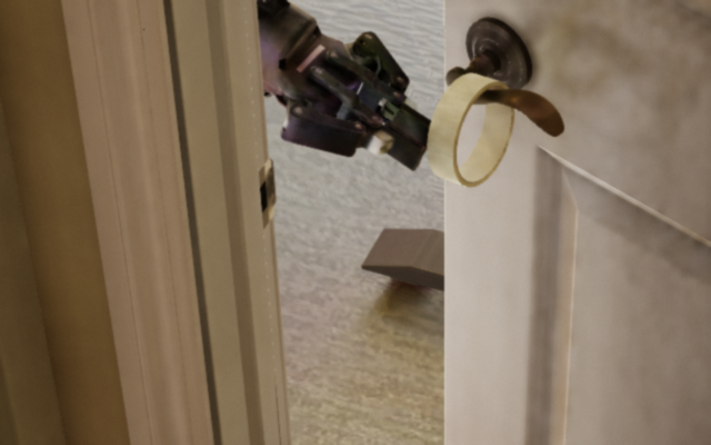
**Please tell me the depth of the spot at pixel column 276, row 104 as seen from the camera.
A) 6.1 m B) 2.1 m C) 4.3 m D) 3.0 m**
D

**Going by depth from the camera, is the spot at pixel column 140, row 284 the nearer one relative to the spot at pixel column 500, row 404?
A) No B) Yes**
B

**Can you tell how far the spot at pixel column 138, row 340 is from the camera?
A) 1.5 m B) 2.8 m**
A

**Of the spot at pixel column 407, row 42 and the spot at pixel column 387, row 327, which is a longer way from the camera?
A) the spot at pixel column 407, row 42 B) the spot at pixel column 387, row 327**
A

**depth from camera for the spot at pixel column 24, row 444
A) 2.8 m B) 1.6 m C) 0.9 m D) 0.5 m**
B

